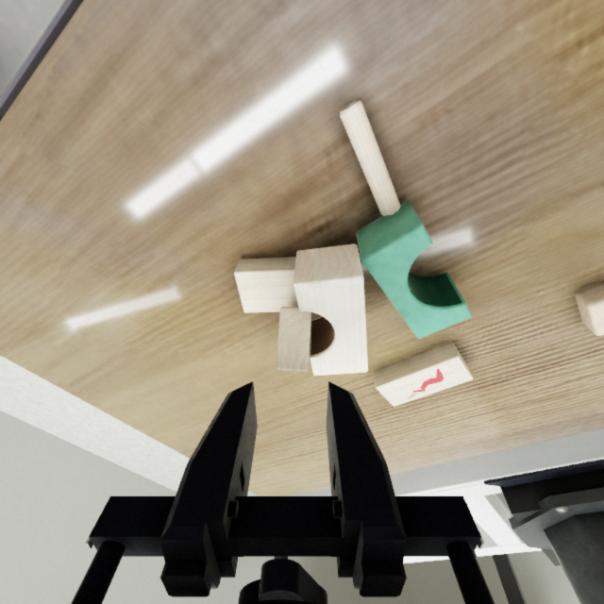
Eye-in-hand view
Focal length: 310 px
How far does the thin wooden peg at (388, 207) lie from the point of view of this shot? Report lengths in centimetres.
13.6
Given 20cm, is the natural rectangle block at (294, 360) nearer the camera than that?
Yep
Report the depth value at the natural wooden arch block at (340, 330). Report lengths in centimetres.
13.9
Estimate the distance from the camera to the spot at pixel (471, 131). Report lengths in centimetres.
12.5
How far off is the green arch block at (395, 244) from whoever took this picture? Report lengths in centimetres.
12.6
What's the spatial distance between the natural wooden arch block at (340, 330) and the natural rectangle block at (294, 360)? Report lengths in centimetres.
2.5
Camera distance of the spot at pixel (70, 117)? Report lengths in centimetres.
12.9
From where this photo was taken, how far away is the spot at pixel (360, 346)? Report lengths in centimetres.
14.5
